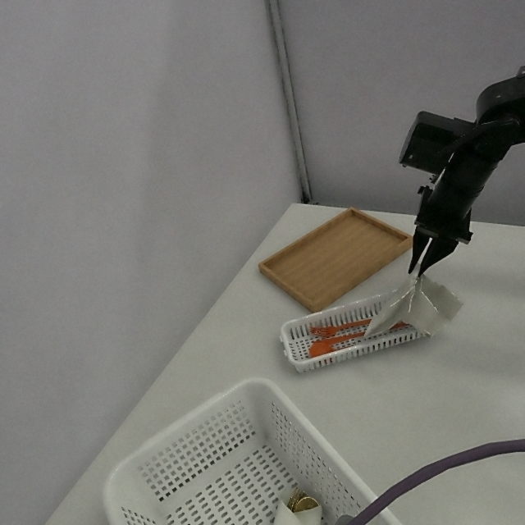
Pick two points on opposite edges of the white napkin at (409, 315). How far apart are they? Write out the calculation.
Physical size ≈ 8.9 cm
Edges: (390, 299), (433, 334)
Size in the image = sqrt((433 - 390)^2 + (334 - 299)^2) = 55 px
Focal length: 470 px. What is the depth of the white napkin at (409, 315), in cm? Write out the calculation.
Depth = focal length * physical size / size in the image = 470 * 8.9 / 55 = 76.1 cm
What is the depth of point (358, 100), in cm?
105.7
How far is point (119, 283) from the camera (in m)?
0.752
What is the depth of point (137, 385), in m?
0.827
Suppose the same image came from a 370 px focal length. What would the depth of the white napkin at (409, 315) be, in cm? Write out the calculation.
Depth = focal length * physical size / size in the image = 370 * 8.9 / 55 = 59.9 cm
